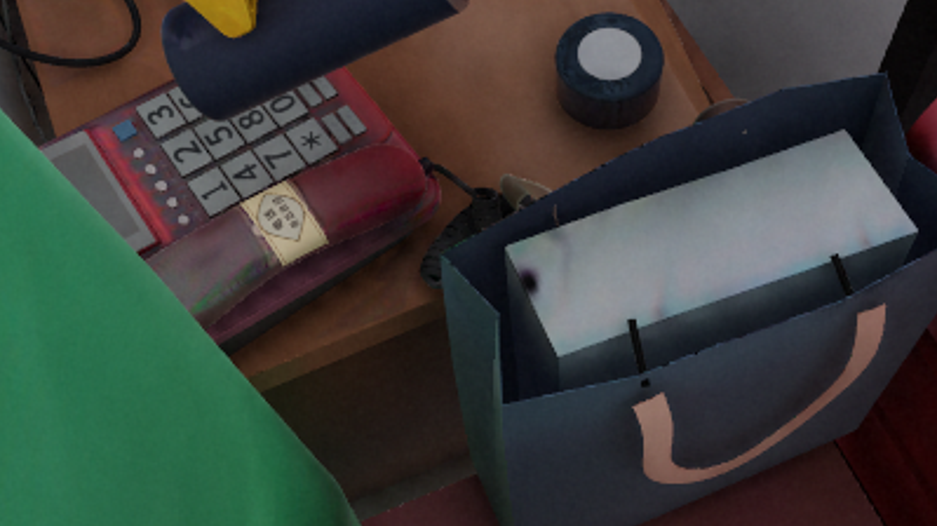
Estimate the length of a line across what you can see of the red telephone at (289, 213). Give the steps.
Physical span ≈ 4.4 cm
Edge pixels: (273, 185), (312, 253)
Span in pixels = √((312 - 273)² + (253 - 185)²) = 78 px
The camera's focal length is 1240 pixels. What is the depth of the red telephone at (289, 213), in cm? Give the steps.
Distance = focal length · physical span / span in pixels = 1240 · 4.4 / 78 = 69.9 cm
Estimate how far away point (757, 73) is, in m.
1.27
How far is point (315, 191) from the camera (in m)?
0.68
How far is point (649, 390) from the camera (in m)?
0.57
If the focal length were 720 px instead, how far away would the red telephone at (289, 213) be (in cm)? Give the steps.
Distance = focal length · physical span / span in pixels = 720 · 4.4 / 78 = 40.6 cm
